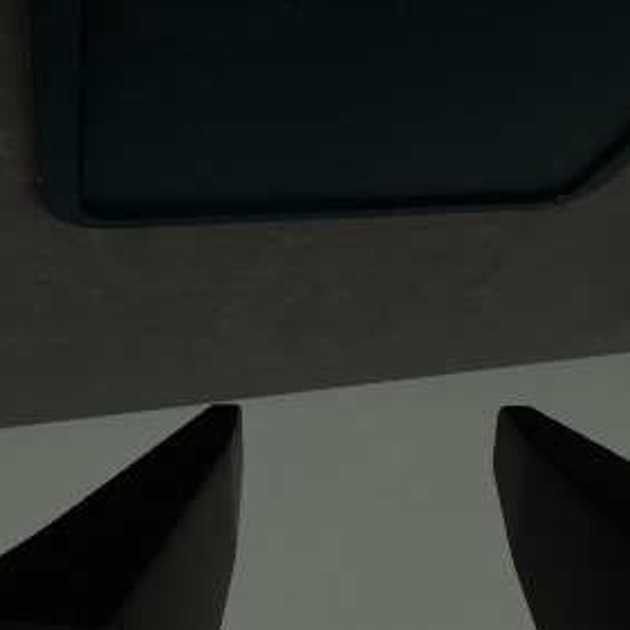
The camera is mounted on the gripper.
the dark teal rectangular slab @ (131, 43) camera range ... 237 millimeters
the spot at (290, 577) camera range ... 688 millimeters
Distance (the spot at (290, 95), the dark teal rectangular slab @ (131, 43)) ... 63 millimeters
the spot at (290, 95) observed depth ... 278 millimeters
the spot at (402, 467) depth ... 755 millimeters
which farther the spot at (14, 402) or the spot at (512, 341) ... The spot at (512, 341)
